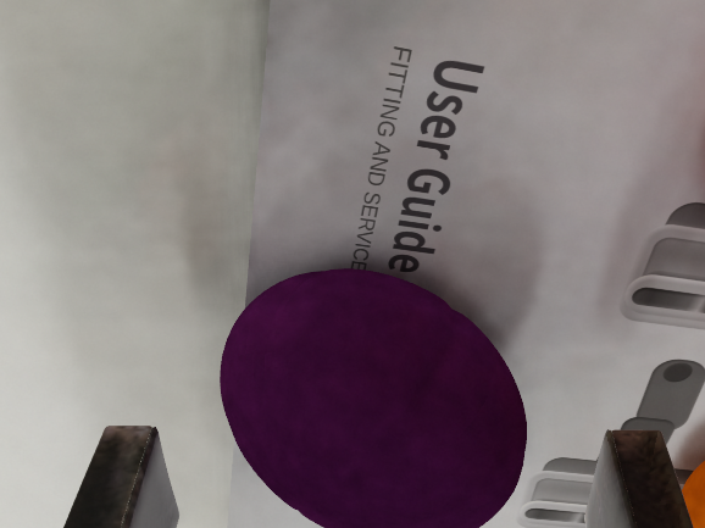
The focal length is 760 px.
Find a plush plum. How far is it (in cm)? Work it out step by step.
Position in the image: (349, 403)
Edge pixels: (240, 315), (507, 500)
Apparent size = sqrt((507 - 240)^2 + (500 - 315)^2) = 325 px
Actual size: about 4.5 cm
Distance = focal length * actual size / apparent size = 760 * 4.5 / 325 = 10.5 cm
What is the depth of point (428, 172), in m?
0.111
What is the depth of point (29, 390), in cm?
14.4
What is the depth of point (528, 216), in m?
0.116
